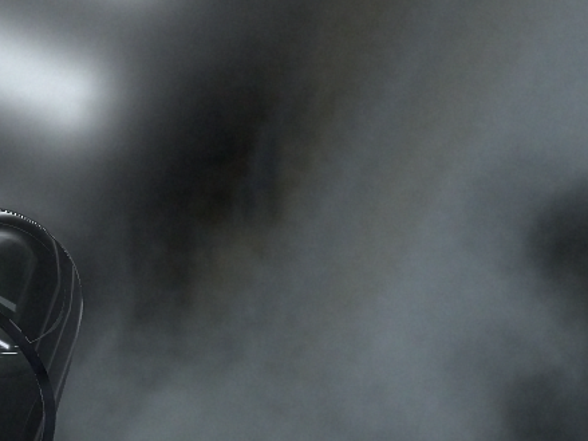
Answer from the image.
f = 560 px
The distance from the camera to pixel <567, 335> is 17.4 cm.
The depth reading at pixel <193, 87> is 13.2 cm.
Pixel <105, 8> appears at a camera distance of 12.1 cm.
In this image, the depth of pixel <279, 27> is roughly 13.0 cm.
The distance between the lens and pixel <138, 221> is 14.1 cm.
